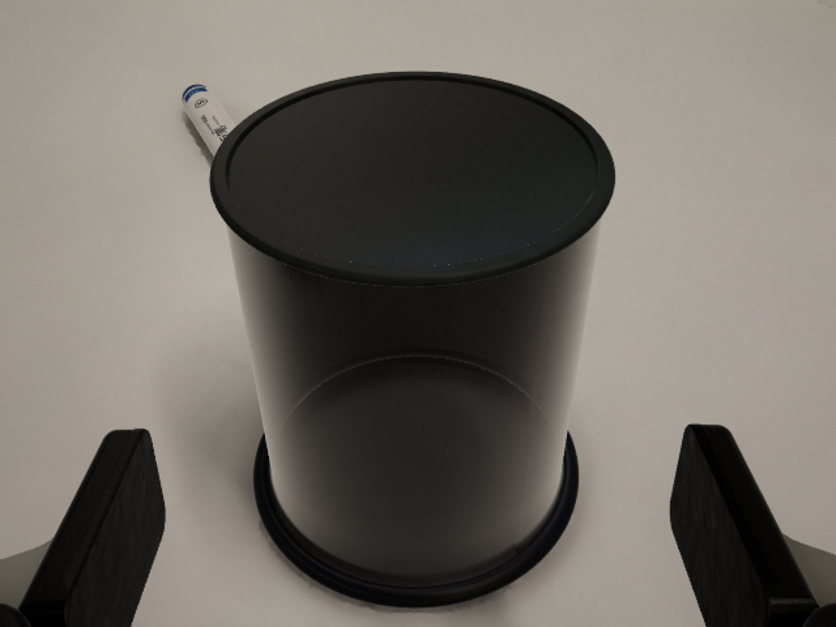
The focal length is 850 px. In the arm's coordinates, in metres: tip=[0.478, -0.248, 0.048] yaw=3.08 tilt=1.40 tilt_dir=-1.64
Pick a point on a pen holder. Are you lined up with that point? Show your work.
Pen holder: pixel (440, 320)
Spot straight below the gripper: below the image
Offset right in the image ~ 0.004 m
Offset up in the image ~ 0.012 m
Image right, in the arm's axes = (cos(yaw), sin(yaw)) = (cos(3.08), sin(3.08)) = (-0.998, 0.062)
Image up, in the arm's axes = (-sin(yaw), cos(yaw)) = (-0.062, -0.998)
Move = offset right * image right + offset up * image up = 0.004 * (-0.998, 0.062) + 0.012 * (-0.062, -0.998) = (-0.005, -0.012) m
Target = tip + move = (0.478, -0.248) + (-0.005, -0.012) = (0.473, -0.260) m
Length of the move = sqrt((-0.005)**2 + (-0.012)**2) = 0.013 m
Lined up (within 0.02 m)? 0.013 < 0.02, so yes
